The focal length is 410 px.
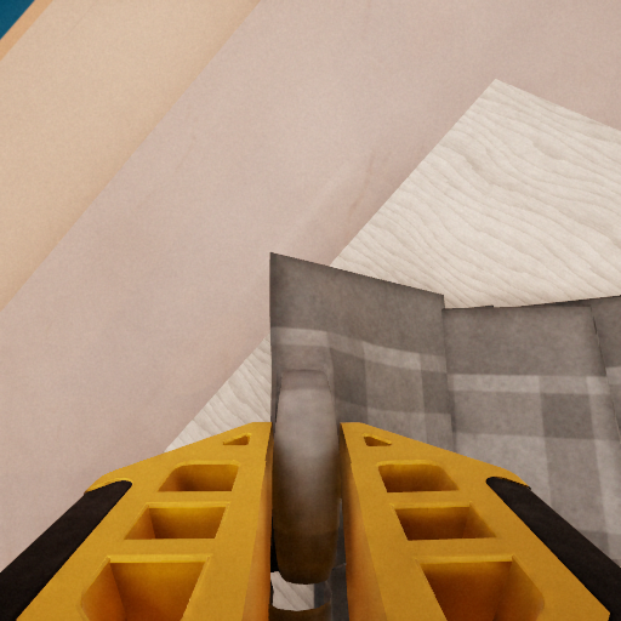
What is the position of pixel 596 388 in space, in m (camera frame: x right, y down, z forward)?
(0.091, 0.025, 0.130)

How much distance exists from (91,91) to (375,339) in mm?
352

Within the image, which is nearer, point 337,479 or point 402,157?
point 337,479

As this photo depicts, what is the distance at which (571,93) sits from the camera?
0.27 meters

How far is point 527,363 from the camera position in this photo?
0.14 metres

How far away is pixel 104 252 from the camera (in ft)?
1.20

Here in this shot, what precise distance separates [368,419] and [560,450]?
0.214ft

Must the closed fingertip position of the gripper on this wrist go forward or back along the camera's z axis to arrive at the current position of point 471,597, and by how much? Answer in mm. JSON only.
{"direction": "back", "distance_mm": 45}

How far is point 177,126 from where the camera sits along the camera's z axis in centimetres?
38.2

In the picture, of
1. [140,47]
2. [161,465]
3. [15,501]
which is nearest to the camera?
[161,465]

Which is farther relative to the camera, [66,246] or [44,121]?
[66,246]

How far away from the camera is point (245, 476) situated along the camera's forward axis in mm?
64

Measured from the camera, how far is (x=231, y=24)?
39.7 centimetres

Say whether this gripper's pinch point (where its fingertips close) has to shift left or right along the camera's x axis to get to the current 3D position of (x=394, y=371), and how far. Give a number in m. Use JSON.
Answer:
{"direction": "right", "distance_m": 0.027}

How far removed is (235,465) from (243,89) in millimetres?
380

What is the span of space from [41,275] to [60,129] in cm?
13.2

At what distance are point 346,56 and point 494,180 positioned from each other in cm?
24.1

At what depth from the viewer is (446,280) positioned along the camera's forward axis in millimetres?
163

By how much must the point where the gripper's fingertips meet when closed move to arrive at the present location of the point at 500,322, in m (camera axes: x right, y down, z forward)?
(0.068, -0.025, 0.051)

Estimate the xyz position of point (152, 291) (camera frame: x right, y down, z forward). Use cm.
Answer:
(-12.9, -1.5, 33.5)

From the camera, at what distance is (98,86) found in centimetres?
34.3

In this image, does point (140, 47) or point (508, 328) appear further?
point (140, 47)

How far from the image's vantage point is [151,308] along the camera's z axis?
0.33m

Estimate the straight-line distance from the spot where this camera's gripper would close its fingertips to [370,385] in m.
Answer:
0.03

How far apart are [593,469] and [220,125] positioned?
0.36m

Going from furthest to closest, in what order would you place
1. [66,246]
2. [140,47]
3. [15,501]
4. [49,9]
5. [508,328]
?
[66,246]
[140,47]
[15,501]
[49,9]
[508,328]

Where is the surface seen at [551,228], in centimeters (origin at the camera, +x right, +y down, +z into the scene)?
(9.2, -3.1, 15.7)
